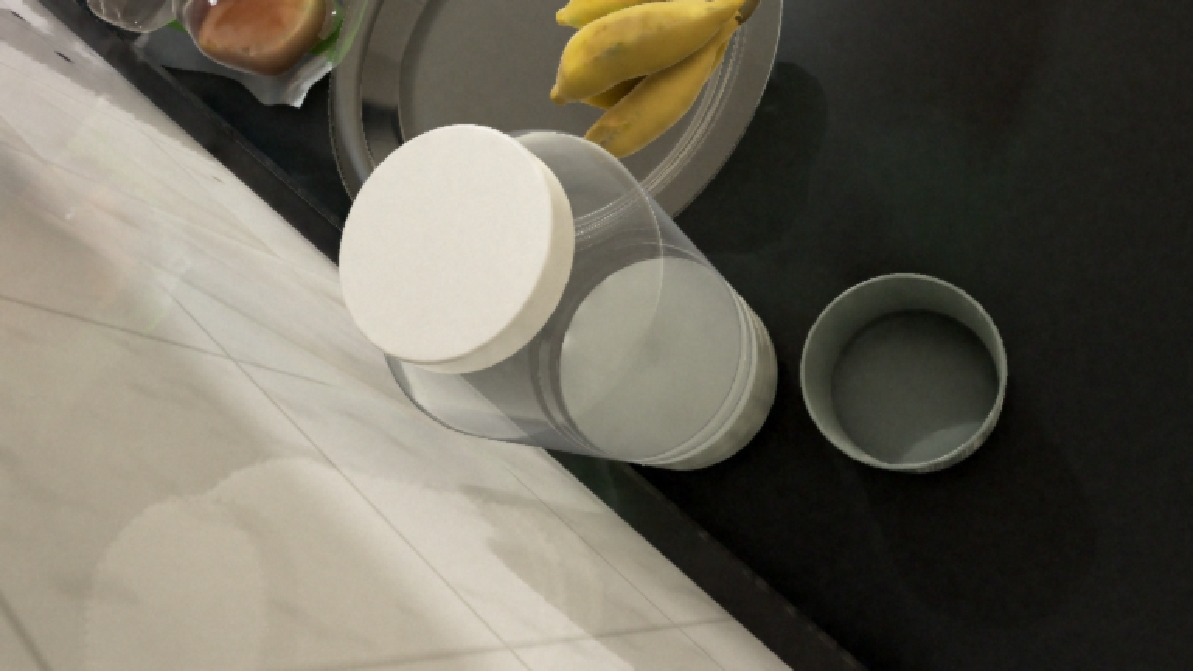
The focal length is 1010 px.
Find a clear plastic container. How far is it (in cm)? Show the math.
Location: (684, 350)
Edge pixels: (541, 447), (669, 216)
Size in the image = √((669 - 541)² + (447 - 216)²) = 264 px
Physical size ≈ 10.7 cm
Distance from the camera = focal length × physical size / size in the image = 1010 × 10.7 / 264 = 40.9 cm
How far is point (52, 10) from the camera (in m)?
0.891
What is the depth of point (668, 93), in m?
0.598
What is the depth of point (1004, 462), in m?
0.533
